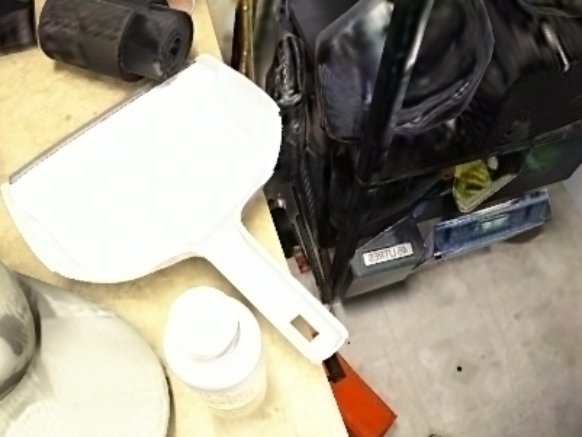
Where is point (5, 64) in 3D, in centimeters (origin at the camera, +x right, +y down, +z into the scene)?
(-34.1, -17.7, 53.2)

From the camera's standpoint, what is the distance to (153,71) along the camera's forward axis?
0.466m

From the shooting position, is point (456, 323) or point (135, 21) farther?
point (456, 323)

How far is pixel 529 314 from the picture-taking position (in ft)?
4.426

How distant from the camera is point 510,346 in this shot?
1307 mm

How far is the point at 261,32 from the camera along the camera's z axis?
120.6 centimetres

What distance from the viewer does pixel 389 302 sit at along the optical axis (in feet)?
4.494

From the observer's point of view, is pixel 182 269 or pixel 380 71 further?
pixel 380 71

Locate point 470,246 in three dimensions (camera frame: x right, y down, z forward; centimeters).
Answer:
(39.5, 6.2, 108.9)

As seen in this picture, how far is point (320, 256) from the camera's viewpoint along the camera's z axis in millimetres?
1390

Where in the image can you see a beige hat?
[51, 408]

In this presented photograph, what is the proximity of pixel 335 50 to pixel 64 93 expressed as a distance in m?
0.390

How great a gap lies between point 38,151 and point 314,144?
88.4 cm

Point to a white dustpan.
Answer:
(160, 179)

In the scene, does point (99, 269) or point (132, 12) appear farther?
point (132, 12)

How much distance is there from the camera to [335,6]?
1069 millimetres

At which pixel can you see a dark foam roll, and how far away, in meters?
(96,7), 0.447 meters

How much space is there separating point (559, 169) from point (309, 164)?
0.785 m

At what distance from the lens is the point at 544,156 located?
4.338 ft

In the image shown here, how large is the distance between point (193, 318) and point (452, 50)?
1.922ft
